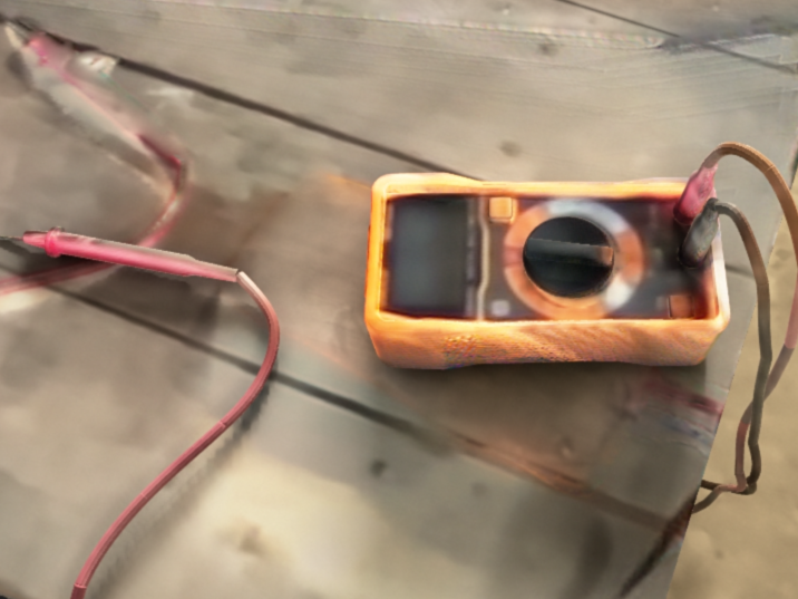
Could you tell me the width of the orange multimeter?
~7 cm.

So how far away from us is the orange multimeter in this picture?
~32 cm.

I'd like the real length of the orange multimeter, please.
~13 cm.

